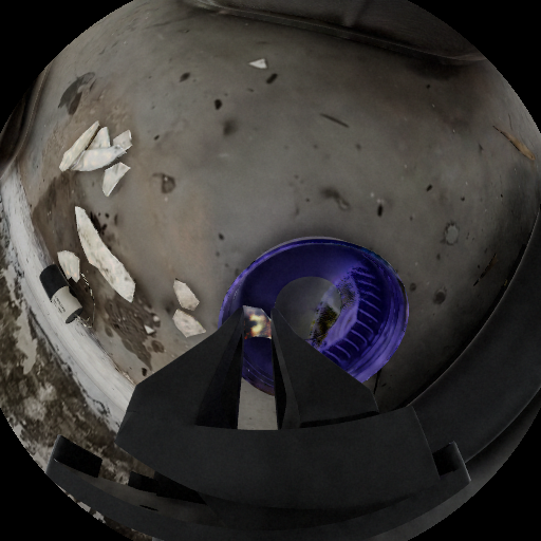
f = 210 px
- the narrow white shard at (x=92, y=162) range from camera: 10.9 cm
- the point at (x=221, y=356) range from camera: 5.9 cm
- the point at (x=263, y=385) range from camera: 12.0 cm
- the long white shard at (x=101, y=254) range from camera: 13.1 cm
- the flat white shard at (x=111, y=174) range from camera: 11.4 cm
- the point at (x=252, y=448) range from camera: 3.0 cm
